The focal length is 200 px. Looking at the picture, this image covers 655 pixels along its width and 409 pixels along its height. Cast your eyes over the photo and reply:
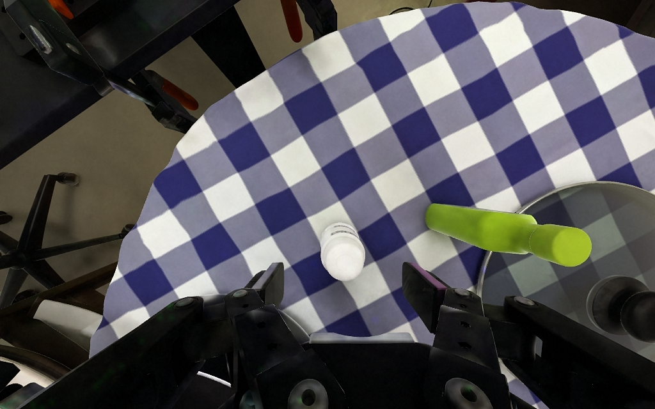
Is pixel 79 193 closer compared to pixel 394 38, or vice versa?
pixel 394 38

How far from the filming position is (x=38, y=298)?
535mm

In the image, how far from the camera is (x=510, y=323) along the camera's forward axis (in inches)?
2.73

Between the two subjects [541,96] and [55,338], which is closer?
[541,96]

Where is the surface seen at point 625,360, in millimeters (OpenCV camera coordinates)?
(72, 38, 47)

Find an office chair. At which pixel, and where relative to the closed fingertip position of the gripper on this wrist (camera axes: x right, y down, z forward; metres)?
[27, 250], offset (-1.257, 0.145, 0.684)

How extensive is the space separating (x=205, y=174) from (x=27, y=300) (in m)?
0.85

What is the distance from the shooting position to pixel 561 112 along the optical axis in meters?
0.22

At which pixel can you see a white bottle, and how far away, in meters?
[345, 250], 0.154 meters

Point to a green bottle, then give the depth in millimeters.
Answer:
(442, 220), 187 millimeters

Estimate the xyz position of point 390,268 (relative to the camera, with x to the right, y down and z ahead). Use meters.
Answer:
(0.072, 0.073, 0.226)

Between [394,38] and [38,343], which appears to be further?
[38,343]

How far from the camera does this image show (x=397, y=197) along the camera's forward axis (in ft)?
0.73

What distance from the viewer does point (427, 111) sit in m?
0.22

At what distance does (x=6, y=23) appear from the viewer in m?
0.16

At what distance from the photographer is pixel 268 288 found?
0.09 m

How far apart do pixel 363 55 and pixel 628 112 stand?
0.973 ft

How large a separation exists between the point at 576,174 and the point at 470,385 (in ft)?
1.05

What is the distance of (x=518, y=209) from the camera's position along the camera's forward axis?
0.22 meters

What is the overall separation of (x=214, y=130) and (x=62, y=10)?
12.6cm
